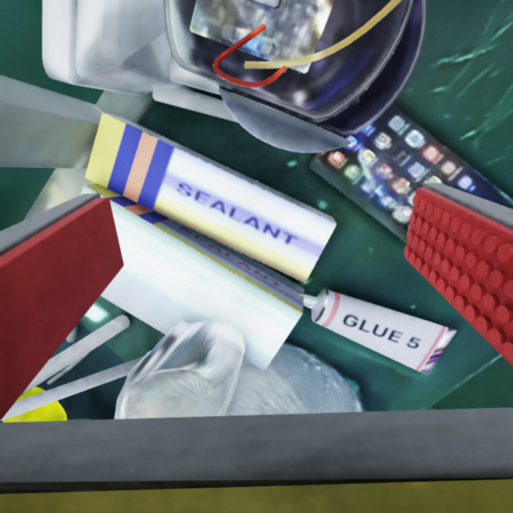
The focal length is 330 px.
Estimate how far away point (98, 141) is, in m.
0.28
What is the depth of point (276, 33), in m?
0.13
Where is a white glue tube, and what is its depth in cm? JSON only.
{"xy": [345, 316], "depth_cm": 30.0}
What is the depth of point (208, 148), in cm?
31.2
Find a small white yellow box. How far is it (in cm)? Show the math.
Position in the image: (266, 216)
Endpoints: (94, 143), (322, 251)
Span in pixels = √((322 - 94)² + (251 - 143)²) = 252 px
Actual span ≈ 21.6 cm
Depth = focal length · actual span / span in pixels = 330 · 21.6 / 252 = 28.3 cm
